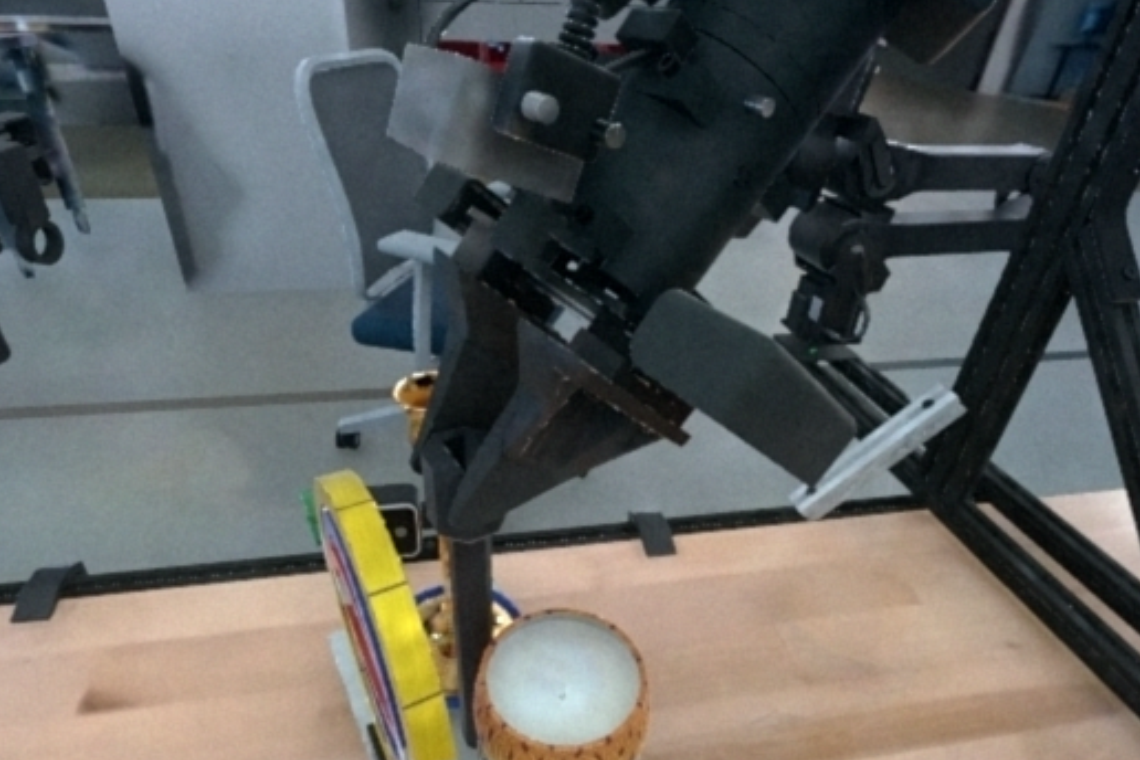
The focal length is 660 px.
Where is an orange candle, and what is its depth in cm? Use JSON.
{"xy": [568, 734], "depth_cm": 21.5}
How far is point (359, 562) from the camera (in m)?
0.197
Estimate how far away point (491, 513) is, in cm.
21.3
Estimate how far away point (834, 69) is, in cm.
18.0
